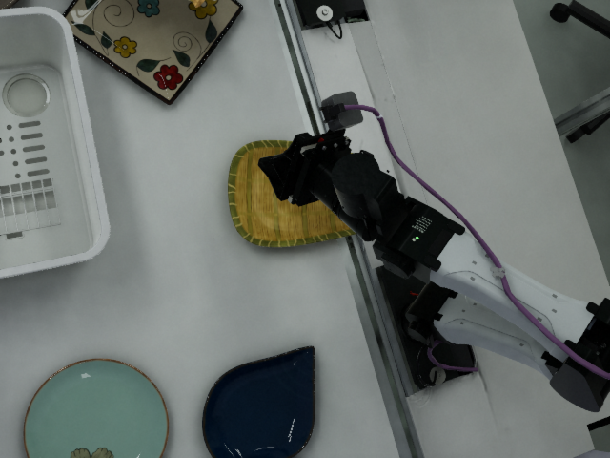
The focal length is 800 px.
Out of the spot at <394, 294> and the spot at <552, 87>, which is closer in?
The spot at <394, 294>.

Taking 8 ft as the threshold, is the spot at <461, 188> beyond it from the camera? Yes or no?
No.

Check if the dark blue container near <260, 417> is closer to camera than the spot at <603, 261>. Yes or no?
Yes.

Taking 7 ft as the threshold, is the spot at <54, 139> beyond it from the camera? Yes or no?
No.

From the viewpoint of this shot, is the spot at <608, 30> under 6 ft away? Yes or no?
No.

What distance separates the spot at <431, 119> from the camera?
Approximately 4.4 ft.

